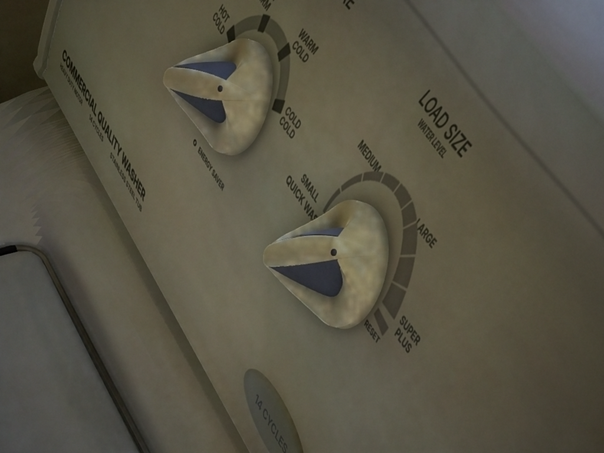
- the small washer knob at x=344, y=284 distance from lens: 26.3 inches.
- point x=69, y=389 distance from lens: 31.1 inches.
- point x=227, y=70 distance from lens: 29.1 inches.
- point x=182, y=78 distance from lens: 29.3 inches.
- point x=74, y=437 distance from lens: 30.3 inches.
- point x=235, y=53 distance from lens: 29.6 inches.
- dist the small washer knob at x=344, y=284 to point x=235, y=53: 4.6 inches.
